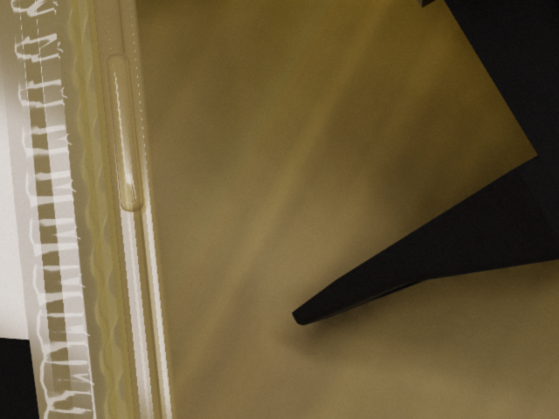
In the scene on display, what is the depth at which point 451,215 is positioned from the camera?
421 millimetres

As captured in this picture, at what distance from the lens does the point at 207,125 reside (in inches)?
19.20

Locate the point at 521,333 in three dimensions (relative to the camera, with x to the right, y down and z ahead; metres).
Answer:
(0.055, 0.028, 0.481)

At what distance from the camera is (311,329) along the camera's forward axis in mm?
479

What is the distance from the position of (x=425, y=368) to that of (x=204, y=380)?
5.0 cm

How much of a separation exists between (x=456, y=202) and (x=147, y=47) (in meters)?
0.080

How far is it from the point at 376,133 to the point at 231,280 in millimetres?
48

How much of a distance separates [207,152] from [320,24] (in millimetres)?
41

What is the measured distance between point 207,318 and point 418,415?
53mm

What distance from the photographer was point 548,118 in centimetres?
40.6

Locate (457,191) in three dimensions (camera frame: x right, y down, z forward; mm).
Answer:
(41, -4, 488)

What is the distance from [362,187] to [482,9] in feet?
0.284

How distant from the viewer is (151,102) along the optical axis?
0.488m

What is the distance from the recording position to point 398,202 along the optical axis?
486 millimetres

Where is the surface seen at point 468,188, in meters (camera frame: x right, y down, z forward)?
(0.044, -0.005, 0.488)

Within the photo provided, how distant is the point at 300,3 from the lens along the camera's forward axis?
49.5cm

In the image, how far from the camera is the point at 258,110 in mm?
489

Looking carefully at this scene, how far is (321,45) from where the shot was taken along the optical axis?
49.3 cm

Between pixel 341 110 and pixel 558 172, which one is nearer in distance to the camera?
pixel 558 172

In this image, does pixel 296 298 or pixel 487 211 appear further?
pixel 296 298

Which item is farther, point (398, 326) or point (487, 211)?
point (398, 326)
